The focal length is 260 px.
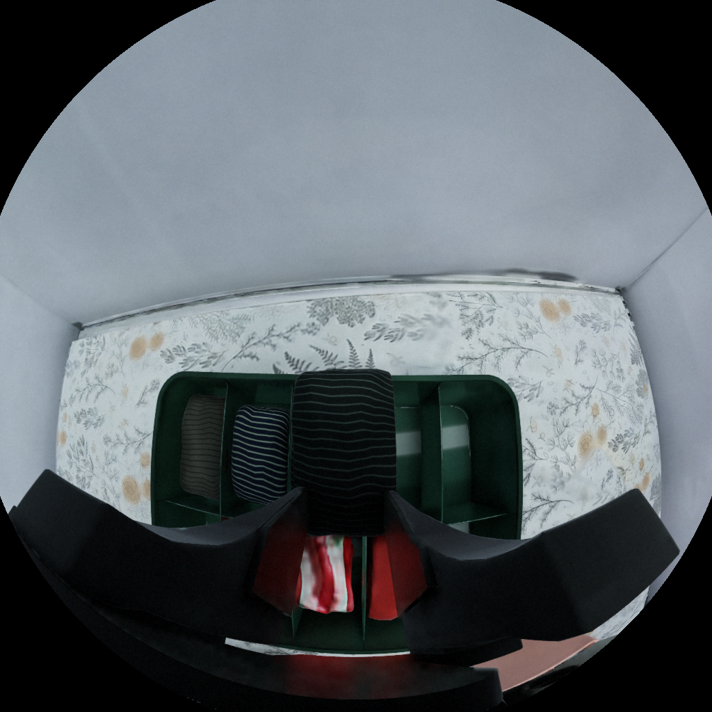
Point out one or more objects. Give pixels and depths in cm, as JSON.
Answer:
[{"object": "black rolled socks", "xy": [327, 401], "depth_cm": 12.9}]

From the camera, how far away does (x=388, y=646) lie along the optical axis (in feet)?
0.389

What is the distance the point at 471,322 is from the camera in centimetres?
30.6

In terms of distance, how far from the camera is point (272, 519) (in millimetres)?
68

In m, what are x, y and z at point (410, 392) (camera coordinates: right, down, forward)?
(0.048, 0.032, 0.228)

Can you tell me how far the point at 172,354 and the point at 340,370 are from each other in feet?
0.907

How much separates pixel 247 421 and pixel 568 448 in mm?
370

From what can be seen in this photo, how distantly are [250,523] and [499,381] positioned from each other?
0.648 ft

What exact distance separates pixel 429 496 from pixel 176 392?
253 millimetres

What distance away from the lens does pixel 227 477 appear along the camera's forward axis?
0.626 ft

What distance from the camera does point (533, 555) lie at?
0.057ft

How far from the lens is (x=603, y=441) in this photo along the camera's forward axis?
0.244m

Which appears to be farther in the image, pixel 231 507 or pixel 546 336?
pixel 546 336

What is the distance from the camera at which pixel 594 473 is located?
23.1 cm

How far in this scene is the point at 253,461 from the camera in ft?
0.614

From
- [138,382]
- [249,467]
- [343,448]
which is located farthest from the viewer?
[138,382]

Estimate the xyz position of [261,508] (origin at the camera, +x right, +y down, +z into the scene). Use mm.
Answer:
(-33, 53, 77)

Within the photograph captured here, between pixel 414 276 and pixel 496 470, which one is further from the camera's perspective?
pixel 414 276
